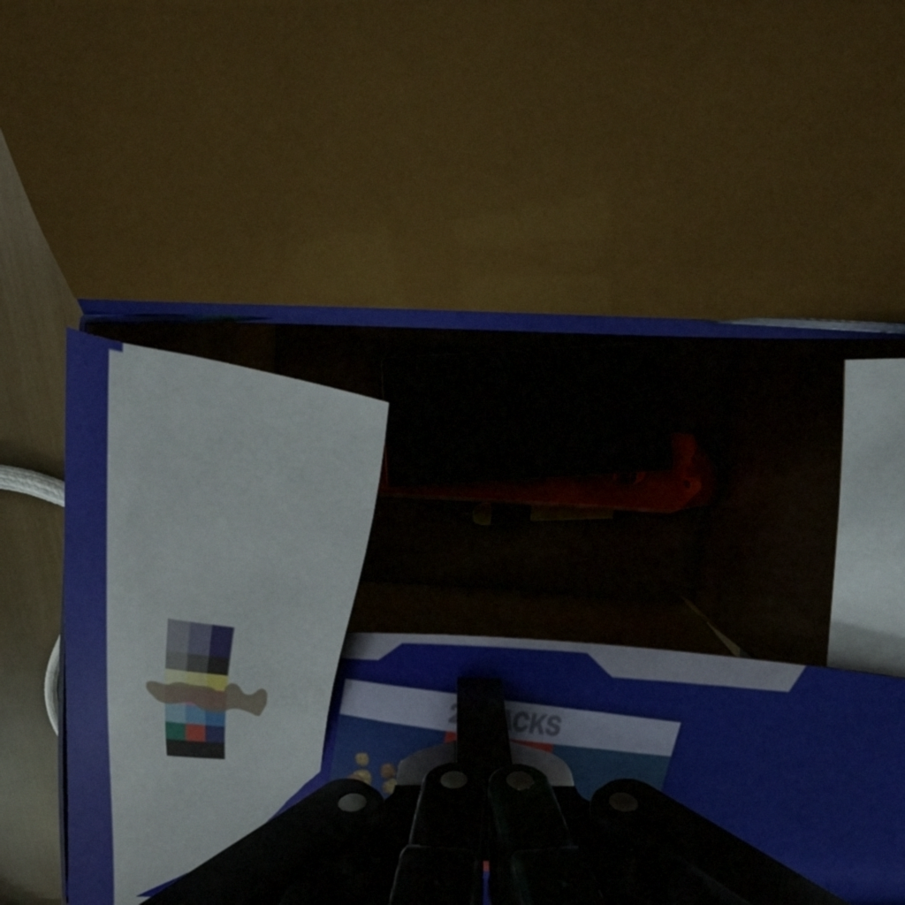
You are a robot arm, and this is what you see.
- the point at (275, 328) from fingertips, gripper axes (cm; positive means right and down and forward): [-9.8, -8.5, +22.0]
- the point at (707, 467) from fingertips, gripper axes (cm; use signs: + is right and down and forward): [+12.8, -1.3, +21.2]
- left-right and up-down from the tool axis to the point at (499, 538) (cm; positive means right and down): [+2.0, +3.0]
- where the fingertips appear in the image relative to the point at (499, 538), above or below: below
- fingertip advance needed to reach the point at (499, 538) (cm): 22.5
